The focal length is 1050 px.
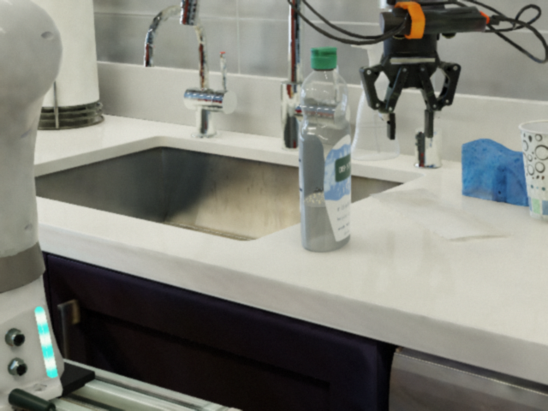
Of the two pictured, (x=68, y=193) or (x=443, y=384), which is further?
(x=68, y=193)

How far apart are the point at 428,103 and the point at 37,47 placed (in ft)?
2.300

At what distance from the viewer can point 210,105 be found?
5.986 ft

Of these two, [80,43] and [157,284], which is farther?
[80,43]

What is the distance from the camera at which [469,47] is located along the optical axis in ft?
5.171

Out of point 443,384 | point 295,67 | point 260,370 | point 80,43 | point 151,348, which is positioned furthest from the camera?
point 80,43

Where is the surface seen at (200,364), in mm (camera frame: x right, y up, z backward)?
(-86, -187, -1231)

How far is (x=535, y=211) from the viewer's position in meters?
1.294

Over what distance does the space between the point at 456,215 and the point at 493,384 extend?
387 millimetres

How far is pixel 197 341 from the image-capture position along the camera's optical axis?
121.4 cm

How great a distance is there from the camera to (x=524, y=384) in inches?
37.41

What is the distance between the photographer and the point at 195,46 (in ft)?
6.333

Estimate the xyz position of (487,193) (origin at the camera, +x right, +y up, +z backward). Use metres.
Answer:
(0.284, 0.016, -1.390)

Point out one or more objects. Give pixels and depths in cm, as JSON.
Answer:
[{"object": "large chrome faucet spout", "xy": [297, 28], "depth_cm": 168.3}, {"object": "dish soap bottle", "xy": [325, 168], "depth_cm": 115.8}, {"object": "small chrome faucet gooseneck", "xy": [150, 38], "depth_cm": 171.5}]

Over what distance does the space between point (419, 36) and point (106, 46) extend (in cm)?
91.5

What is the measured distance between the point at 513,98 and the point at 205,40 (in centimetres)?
56.1

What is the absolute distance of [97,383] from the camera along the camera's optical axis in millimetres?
1047

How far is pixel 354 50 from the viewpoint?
1.710 metres
